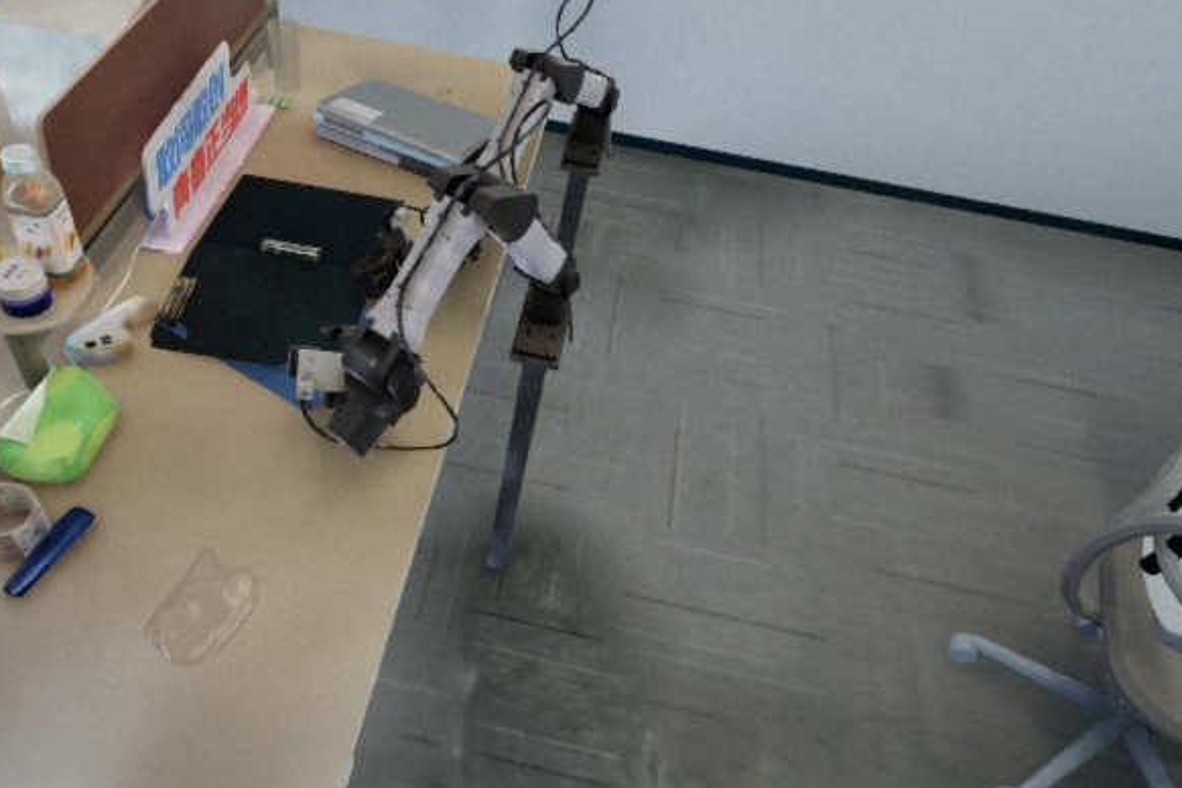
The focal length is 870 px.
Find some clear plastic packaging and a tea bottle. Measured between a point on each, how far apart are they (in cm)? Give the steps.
Clear plastic packaging: pixel (202, 626), depth ≈ 104.3 cm
Tea bottle: pixel (31, 198), depth ≈ 107.5 cm
Offset across the image ≈ 57.2 cm
Depth offset = 107.5 - 104.3 = 3.2 cm
Total distance = sqrt(offset across the image^2 + depth offset^2) = sqrt(57.2^2 + 3.2^2) = 57.3 cm
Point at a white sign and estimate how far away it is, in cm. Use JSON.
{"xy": [208, 114], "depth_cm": 151.8}
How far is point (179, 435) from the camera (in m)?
1.24
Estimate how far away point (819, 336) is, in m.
2.62
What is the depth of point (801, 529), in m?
2.18
